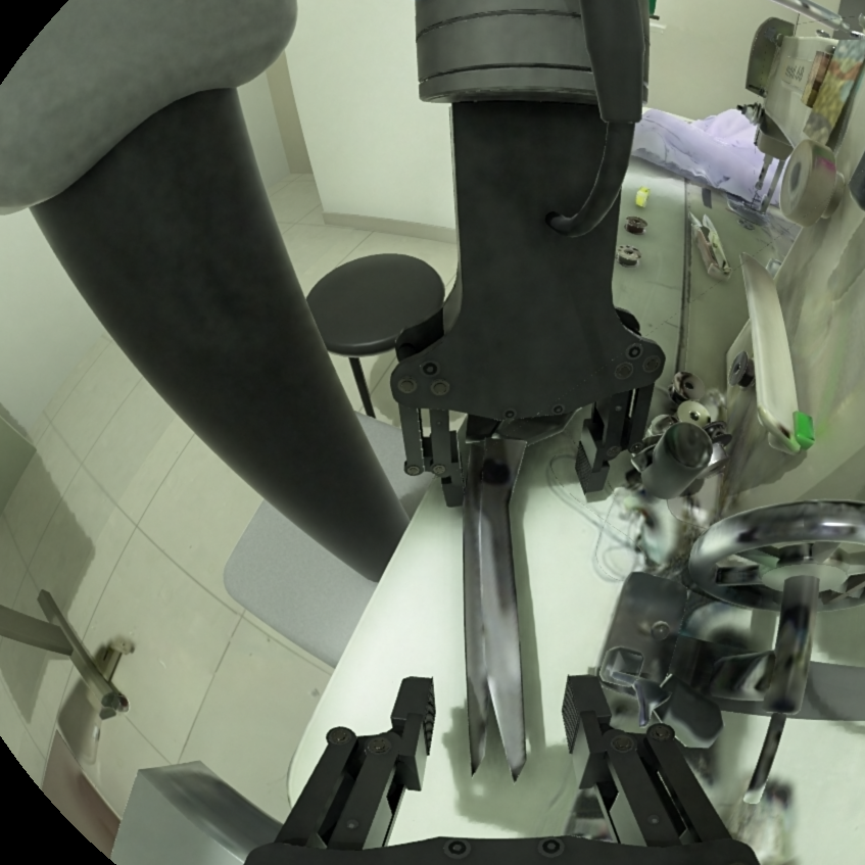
After a 8.9 cm push forward along its pointing axis, is the end effector still shy of the scissors at (486,545)? Answer yes or no. no
After a 10 cm push forward along its pointing axis, is the end effector still shy of the picture cards at (820,125)? Answer yes or no. no
After a 1.8 cm push forward along its pointing axis, is the end effector still shy of the reverse lever at (770,371)? Answer yes or no. yes
After a 2 cm push forward along its pointing axis, is the end effector still shy of the stitch dial at (802,171)? Answer yes or no. yes
